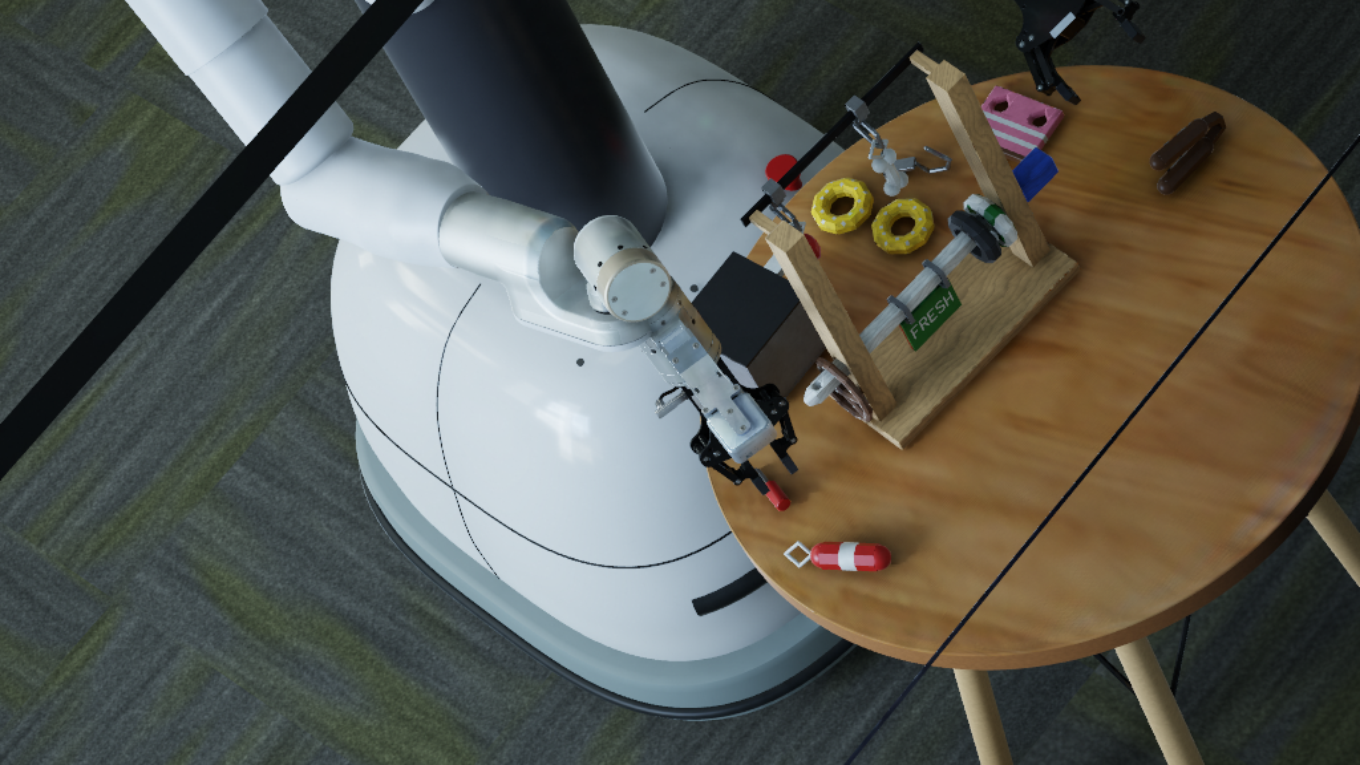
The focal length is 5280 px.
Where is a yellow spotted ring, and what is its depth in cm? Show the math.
Position in the image: (842, 221)
Edge pixels: (820, 228), (864, 183)
Size in pixels = √((864 − 820)² + (228 − 183)²) = 63 px
Actual size ≈ 5.6 cm
Depth = focal length × actual size ÷ size in pixels = 5280 × 5.6 ÷ 63 = 469.3 cm
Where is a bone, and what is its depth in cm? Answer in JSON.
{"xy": [895, 177], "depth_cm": 444.2}
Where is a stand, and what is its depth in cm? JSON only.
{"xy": [930, 385], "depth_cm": 452.2}
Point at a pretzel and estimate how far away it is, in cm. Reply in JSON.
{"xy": [854, 396], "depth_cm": 444.8}
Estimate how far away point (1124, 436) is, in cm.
444.5
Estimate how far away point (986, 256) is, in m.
4.486
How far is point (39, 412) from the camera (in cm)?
319.6
